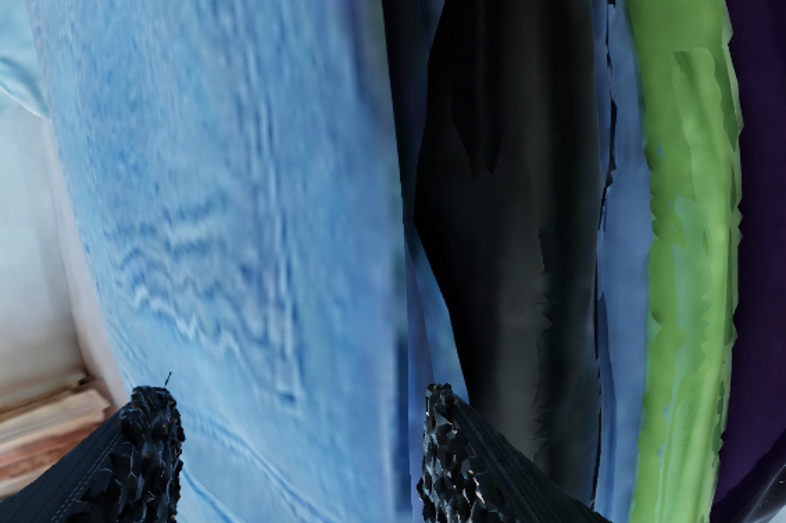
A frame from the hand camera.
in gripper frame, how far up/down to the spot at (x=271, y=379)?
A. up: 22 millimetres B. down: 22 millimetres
B
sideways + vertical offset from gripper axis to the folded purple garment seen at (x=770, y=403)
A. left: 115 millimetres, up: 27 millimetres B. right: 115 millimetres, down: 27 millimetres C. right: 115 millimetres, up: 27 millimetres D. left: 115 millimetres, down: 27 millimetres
B
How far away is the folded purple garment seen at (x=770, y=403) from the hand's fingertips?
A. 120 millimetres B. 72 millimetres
A
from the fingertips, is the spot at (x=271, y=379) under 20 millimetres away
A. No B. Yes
A
